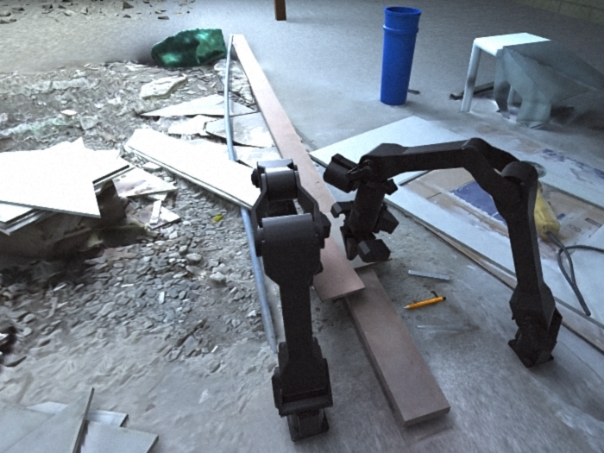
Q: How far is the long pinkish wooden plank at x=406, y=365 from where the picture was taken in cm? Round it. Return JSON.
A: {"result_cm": 73}
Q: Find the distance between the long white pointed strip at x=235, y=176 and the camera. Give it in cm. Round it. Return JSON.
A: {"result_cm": 129}
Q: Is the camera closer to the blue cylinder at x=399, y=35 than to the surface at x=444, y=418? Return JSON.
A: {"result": false}
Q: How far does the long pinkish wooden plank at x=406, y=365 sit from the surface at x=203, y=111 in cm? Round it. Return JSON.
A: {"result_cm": 146}
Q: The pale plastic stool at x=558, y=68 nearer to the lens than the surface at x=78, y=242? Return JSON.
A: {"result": false}
